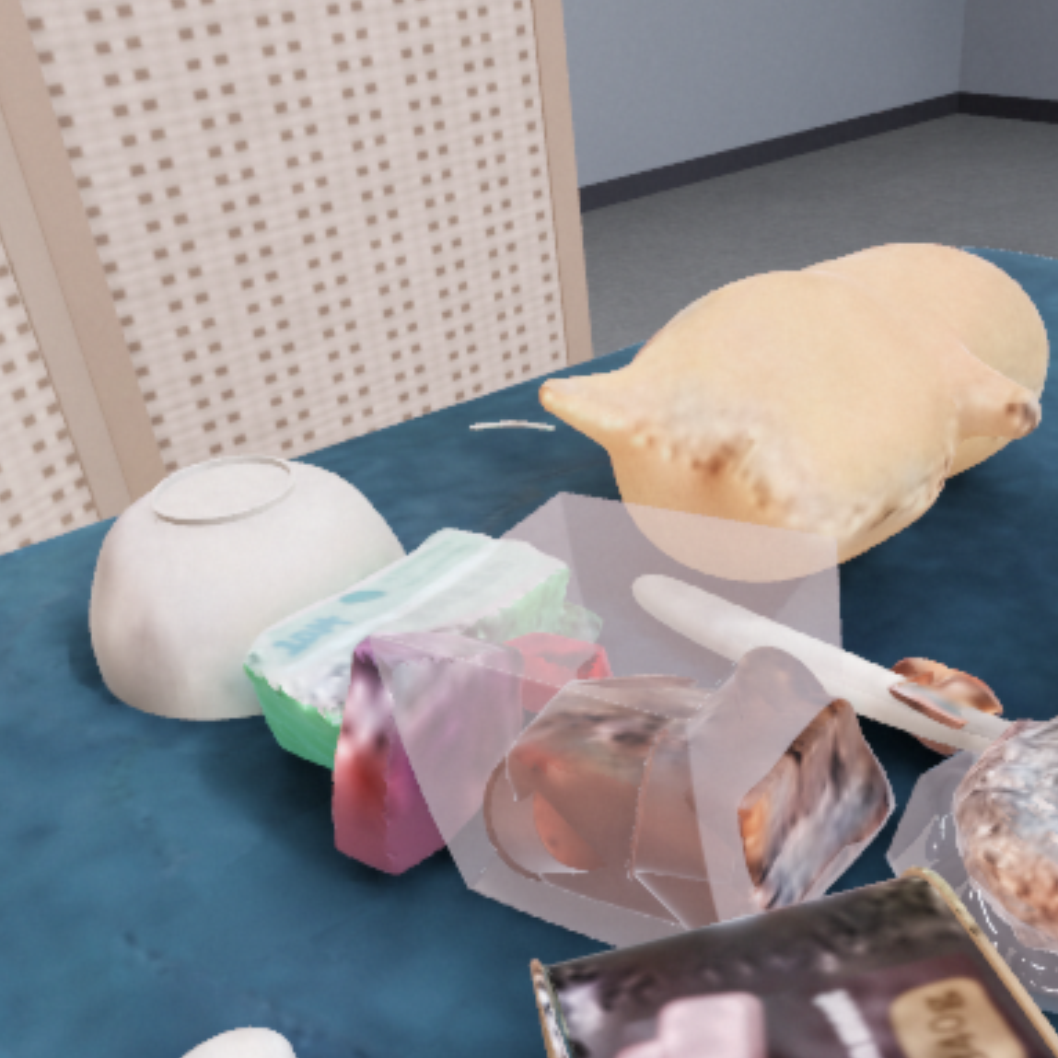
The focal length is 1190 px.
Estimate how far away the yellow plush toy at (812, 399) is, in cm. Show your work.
Physical size ~ 10.1 cm
Edge pixels: (747, 279), (888, 538)
Apparent size = sqrt((888 - 747)**2 + (538 - 279)**2) = 295 px
Distance = focal length * physical size / apparent size = 1190 * 10.1 / 295 = 40.7 cm
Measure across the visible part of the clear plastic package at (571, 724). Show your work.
Physical size ~ 11.1 cm
Edge pixels: (412, 765), (842, 656)
Apparent size = sqrt((842 - 412)**2 + (765 - 656)**2) = 444 px
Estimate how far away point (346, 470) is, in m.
0.566
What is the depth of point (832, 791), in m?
0.306
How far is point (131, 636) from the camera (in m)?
0.398
